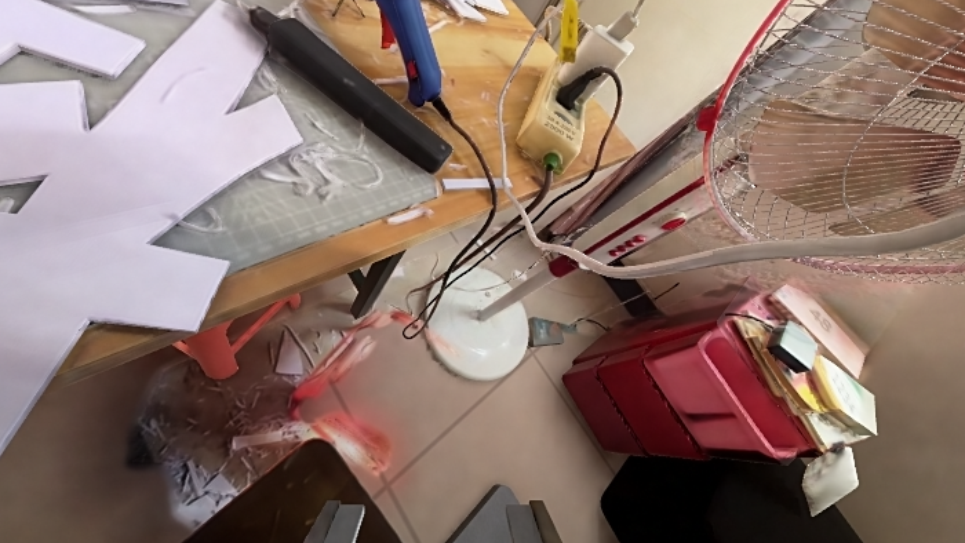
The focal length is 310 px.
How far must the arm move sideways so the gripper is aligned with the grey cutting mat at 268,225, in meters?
Looks like 0.090 m left.

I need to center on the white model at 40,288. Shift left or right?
left

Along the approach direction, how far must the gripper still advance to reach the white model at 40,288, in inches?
It's 0.7 in.

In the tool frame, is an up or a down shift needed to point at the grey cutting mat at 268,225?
You'd move up.

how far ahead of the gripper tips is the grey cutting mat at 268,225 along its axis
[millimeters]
Roughly 69 mm ahead of the tips.

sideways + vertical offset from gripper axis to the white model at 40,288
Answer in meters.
Go 0.146 m left and 0.074 m up.

